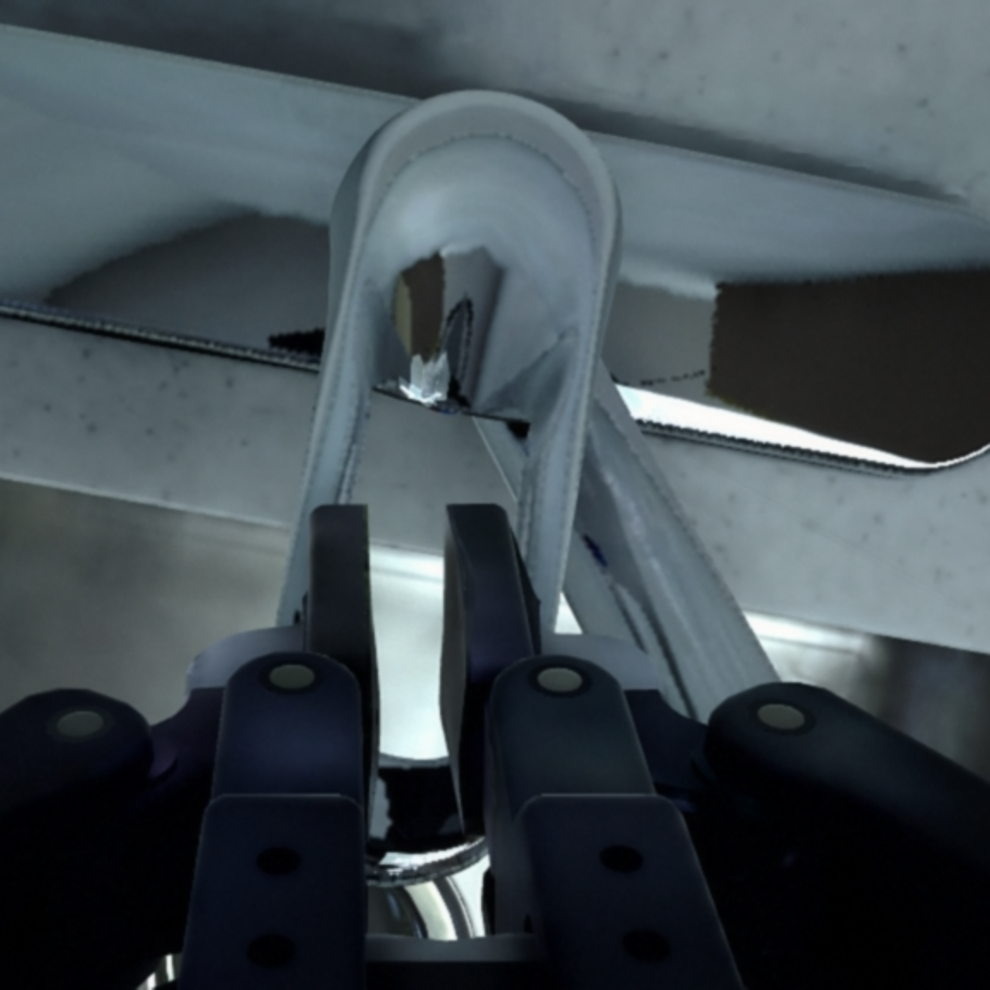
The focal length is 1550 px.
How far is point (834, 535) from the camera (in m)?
0.332
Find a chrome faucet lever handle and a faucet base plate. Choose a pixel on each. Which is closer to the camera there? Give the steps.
Chrome faucet lever handle: pixel (509, 213), depth ≈ 22.1 cm
Faucet base plate: pixel (11, 189), depth ≈ 31.2 cm
Comparison: 22.1 < 31.2
Closer: chrome faucet lever handle
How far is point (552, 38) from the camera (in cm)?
32.2
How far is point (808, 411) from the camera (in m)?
0.315
